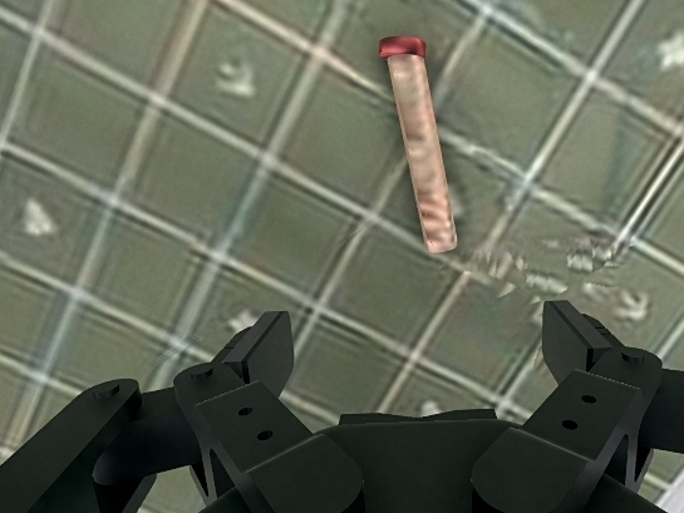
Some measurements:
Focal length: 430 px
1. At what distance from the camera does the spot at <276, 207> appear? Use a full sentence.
The spot at <276, 207> appears at a camera distance of 19.5 centimetres.
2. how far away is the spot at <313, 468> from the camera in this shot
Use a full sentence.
The spot at <313, 468> has a depth from the camera of 6.2 centimetres.
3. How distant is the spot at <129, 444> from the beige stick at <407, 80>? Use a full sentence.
Taking depth into account, the beige stick at <407, 80> and the spot at <129, 444> are 13.7 centimetres apart.
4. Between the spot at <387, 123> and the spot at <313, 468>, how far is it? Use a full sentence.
The estimated distance from the spot at <387, 123> to the spot at <313, 468> is 14.5 centimetres.
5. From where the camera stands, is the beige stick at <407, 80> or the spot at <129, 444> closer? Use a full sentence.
Of the beige stick at <407, 80> and the spot at <129, 444>, the lower depth value goes to the spot at <129, 444>.
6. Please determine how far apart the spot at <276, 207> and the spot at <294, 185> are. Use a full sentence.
The actual distance between the spot at <276, 207> and the spot at <294, 185> is close to 1.3 centimetres.
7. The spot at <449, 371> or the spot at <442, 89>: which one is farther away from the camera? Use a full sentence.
Of the two, the spot at <449, 371> and the spot at <442, 89>, the farther is the spot at <449, 371>.
